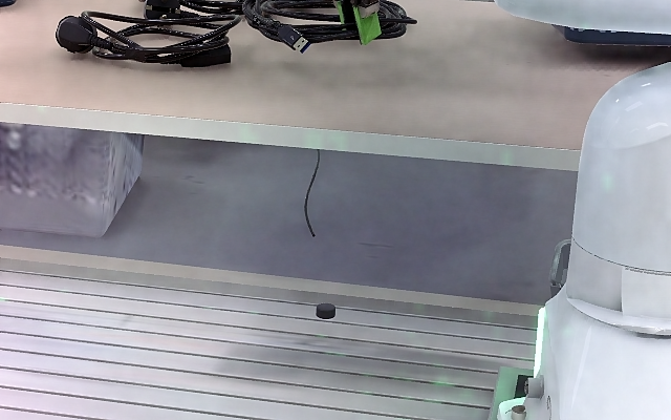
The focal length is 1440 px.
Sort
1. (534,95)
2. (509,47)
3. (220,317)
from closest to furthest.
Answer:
(220,317), (534,95), (509,47)

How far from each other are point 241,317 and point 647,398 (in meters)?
0.432

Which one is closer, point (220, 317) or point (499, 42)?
point (220, 317)

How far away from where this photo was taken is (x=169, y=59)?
1.377 metres

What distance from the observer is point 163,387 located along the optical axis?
3.550 feet

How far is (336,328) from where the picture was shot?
3.903ft

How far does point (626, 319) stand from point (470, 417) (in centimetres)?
19.5

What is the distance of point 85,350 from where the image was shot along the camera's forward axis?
1135 mm

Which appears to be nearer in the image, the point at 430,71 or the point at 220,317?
the point at 220,317

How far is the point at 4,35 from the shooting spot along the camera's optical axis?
1.501 meters

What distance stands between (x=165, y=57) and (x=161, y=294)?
0.255 m

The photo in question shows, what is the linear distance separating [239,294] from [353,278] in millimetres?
2039

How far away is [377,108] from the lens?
1272 millimetres

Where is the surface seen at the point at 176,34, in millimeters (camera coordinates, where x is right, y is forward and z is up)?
(-166, 1502, 183)

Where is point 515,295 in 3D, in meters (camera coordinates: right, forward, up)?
(0.402, 3.219, -0.191)

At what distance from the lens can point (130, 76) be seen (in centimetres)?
135.5

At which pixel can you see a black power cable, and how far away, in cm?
(211, 53), 139.4 cm

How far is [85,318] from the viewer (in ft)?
3.913
